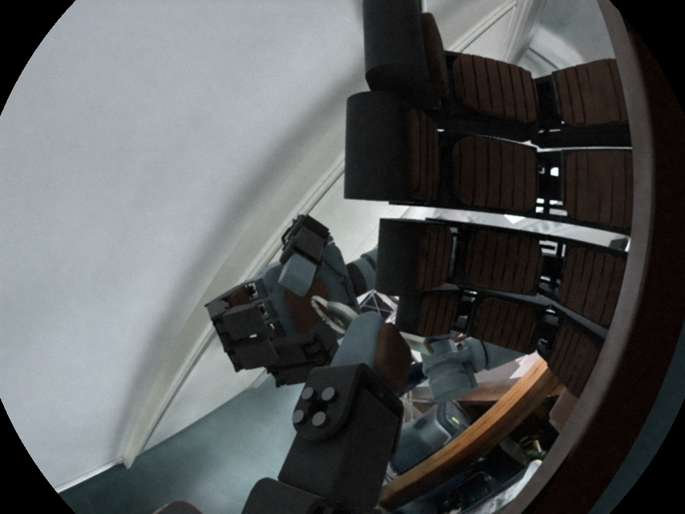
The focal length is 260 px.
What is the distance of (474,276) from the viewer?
2.85 inches

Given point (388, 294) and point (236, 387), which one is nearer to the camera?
point (388, 294)

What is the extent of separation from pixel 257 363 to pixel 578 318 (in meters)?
0.186

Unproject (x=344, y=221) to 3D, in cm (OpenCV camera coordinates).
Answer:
(0.6, -9.2, 65.2)

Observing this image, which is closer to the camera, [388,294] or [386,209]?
[388,294]

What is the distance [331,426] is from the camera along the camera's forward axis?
49 mm

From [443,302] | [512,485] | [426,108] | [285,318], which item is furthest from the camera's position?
[512,485]

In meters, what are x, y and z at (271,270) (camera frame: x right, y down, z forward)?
(-0.071, 0.014, 0.247)

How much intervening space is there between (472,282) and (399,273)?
2.9 centimetres

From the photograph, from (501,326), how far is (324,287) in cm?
20.4

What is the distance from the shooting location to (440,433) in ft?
4.753

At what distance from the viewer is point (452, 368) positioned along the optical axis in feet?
1.296

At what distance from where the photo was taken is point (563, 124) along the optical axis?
0.048 metres

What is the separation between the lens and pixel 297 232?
221 mm

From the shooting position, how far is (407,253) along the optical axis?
6.2cm

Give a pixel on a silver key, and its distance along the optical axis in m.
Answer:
(344, 318), 0.119 m

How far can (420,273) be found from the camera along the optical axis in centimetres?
6.3

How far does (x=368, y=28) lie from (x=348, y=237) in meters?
0.760
